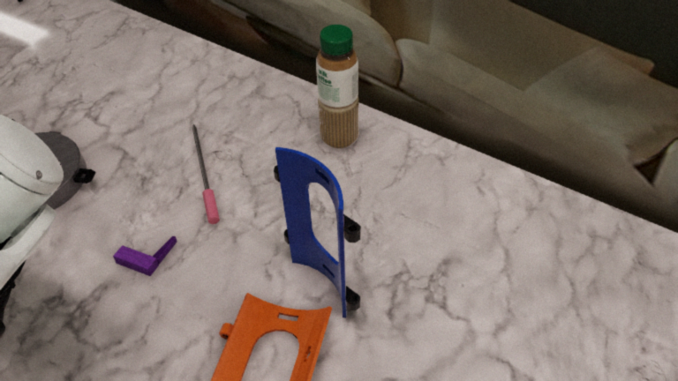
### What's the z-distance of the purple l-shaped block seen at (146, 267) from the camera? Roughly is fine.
approximately 0.66 m

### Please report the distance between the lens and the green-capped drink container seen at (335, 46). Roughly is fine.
approximately 0.68 m

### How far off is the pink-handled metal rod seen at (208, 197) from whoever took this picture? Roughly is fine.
approximately 0.73 m

